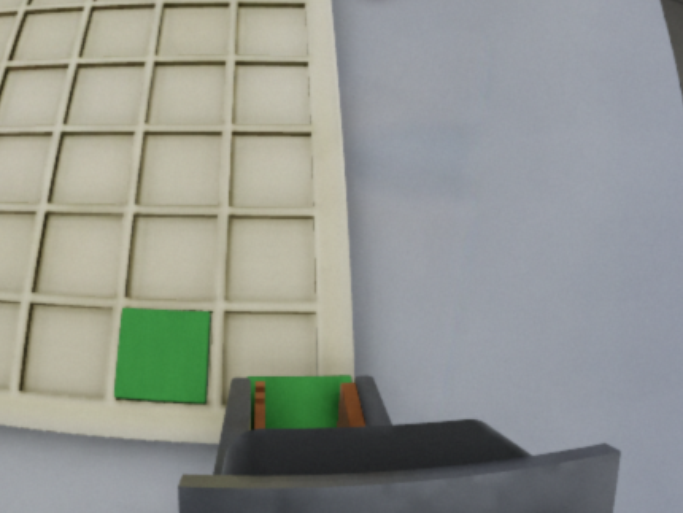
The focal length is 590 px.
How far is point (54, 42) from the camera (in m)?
0.21
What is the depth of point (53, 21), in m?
0.21
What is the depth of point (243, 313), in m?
0.16
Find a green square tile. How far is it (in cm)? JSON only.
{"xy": [165, 361], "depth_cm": 15.0}
